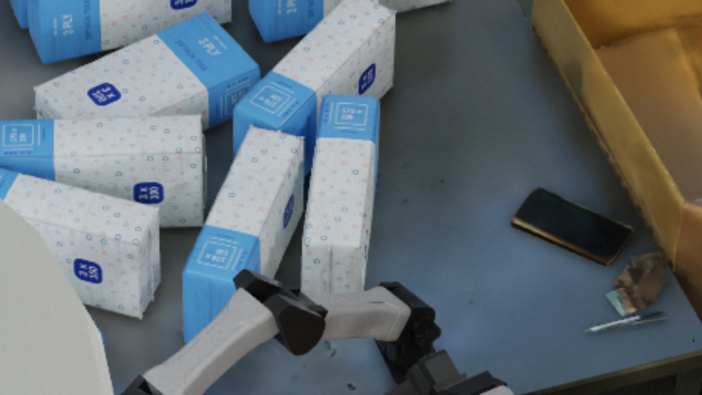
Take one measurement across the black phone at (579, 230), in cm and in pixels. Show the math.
Actual span ~ 16.6 cm
Edge pixels: (521, 205), (623, 249)
Span in pixels = sqrt((623 - 521)**2 + (249 - 205)**2) = 111 px
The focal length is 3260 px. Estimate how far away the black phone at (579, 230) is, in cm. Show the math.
Distance from the camera = focal length * actual span / span in pixels = 3260 * 16.6 / 111 = 487.5 cm
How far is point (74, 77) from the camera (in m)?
4.919
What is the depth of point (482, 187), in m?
4.845
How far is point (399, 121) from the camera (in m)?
4.945
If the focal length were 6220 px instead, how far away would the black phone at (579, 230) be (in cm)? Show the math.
Distance from the camera = focal length * actual span / span in pixels = 6220 * 16.6 / 111 = 930.2 cm
